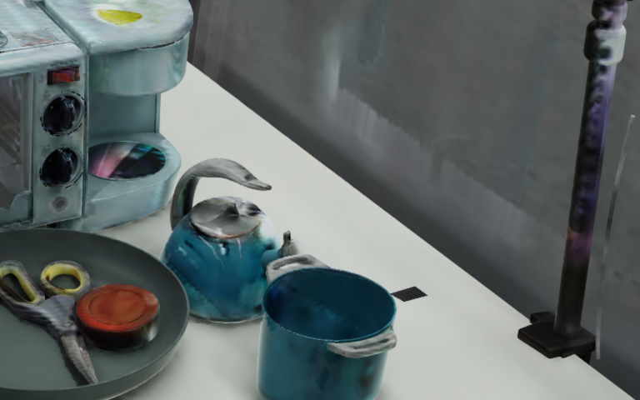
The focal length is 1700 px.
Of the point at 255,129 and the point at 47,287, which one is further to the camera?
the point at 255,129

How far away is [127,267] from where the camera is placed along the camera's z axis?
1.55 metres

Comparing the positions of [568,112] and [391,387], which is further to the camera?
[568,112]

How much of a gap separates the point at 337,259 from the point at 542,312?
20.5 cm

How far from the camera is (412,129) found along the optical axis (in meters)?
2.12

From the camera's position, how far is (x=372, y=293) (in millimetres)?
1460

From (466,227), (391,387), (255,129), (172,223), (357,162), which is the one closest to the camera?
(391,387)

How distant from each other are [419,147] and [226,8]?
0.45 metres

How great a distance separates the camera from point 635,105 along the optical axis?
1.80m

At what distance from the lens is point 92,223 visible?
5.336ft

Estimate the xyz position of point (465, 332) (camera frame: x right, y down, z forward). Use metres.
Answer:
(0.132, 0.121, 1.543)

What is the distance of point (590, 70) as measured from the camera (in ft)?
4.67

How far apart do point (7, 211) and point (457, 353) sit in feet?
1.41

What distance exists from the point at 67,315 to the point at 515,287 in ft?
2.32

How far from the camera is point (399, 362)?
1494 mm

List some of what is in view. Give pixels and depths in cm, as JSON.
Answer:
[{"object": "red-topped cylinder", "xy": [119, 331], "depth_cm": 145.0}, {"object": "teal pot", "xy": [307, 320], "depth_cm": 149.0}, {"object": "scissors", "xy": [35, 310], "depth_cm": 148.3}]

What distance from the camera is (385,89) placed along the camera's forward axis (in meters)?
2.15

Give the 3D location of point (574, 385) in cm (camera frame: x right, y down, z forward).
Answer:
(22.3, 16.2, 148.7)
